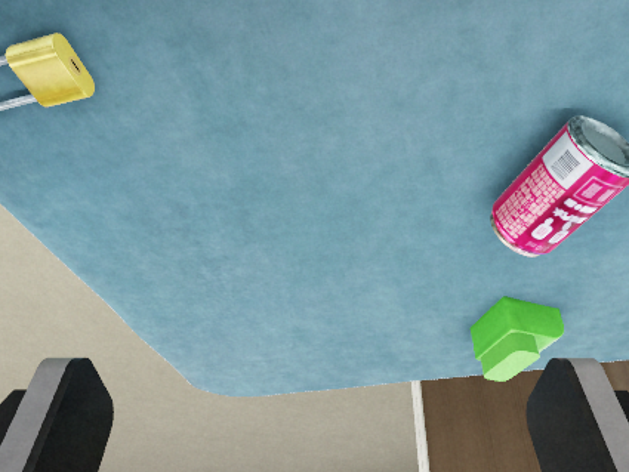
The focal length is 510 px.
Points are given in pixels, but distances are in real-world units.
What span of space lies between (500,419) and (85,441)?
1.282 meters

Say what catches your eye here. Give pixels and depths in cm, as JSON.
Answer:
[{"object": "red drink can", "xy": [572, 185], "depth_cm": 31.2}, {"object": "yellow padlock", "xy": [43, 76], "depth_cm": 30.5}, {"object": "green block", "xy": [508, 339], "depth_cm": 45.9}]

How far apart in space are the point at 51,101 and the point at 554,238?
0.332 meters

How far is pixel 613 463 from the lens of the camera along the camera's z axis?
7.4cm

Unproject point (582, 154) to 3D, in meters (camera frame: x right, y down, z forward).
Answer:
(0.157, -0.047, 0.302)

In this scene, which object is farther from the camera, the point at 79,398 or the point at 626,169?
the point at 626,169

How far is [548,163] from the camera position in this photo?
0.322 meters

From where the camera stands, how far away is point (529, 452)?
1128 mm

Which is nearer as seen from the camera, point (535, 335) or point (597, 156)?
point (597, 156)

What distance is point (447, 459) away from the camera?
3.917 ft

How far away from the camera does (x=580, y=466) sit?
0.080m

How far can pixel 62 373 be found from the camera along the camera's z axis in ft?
0.285

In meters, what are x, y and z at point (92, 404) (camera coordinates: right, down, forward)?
(-0.042, 0.032, 0.094)

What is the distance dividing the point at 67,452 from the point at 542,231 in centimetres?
32.1

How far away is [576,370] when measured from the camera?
86 mm

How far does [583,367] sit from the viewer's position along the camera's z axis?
0.087 meters

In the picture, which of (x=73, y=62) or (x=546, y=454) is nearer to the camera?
(x=546, y=454)
